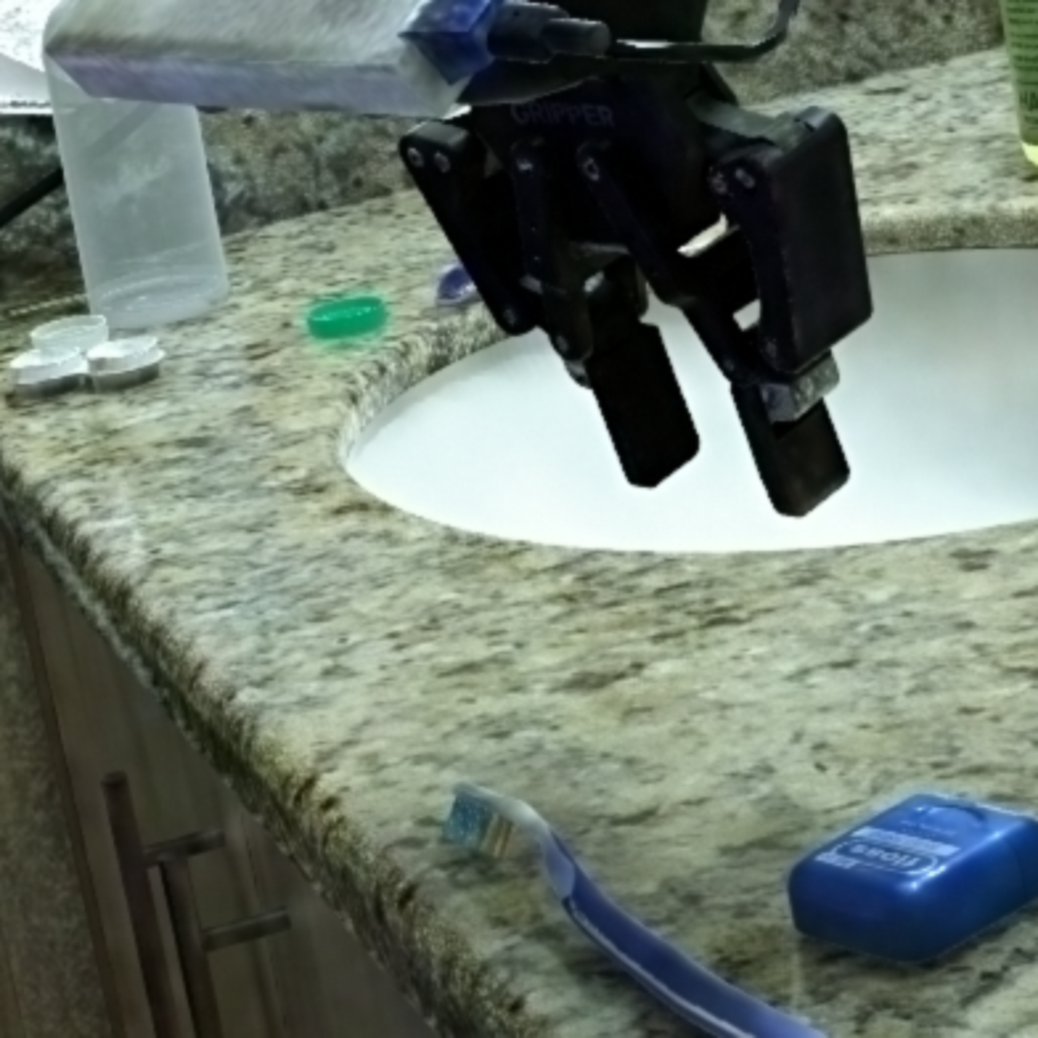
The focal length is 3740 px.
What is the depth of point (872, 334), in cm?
149.8
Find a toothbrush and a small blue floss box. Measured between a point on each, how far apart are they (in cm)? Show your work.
Toothbrush: at (737, 1015), depth: about 76.1 cm
Small blue floss box: at (959, 885), depth: about 79.8 cm
Offset in the image plane: about 5.5 cm
Depth offset = 79.8 - 76.1 = 3.7 cm
Total distance = sqrt(offset in the image plane^2 + depth offset^2) = sqrt(5.5^2 + 3.7^2) = 6.6 cm
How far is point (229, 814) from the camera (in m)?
1.286
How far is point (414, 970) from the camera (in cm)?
87.9
